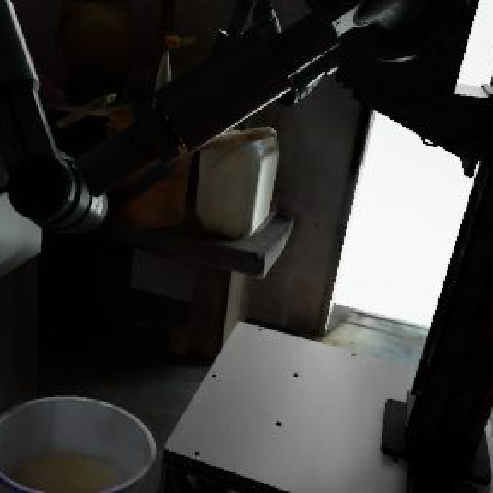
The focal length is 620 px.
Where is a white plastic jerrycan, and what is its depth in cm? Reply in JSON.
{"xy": [237, 197], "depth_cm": 186.9}
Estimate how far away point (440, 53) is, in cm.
86.9
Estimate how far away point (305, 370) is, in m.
1.405
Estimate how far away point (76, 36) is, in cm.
202.7
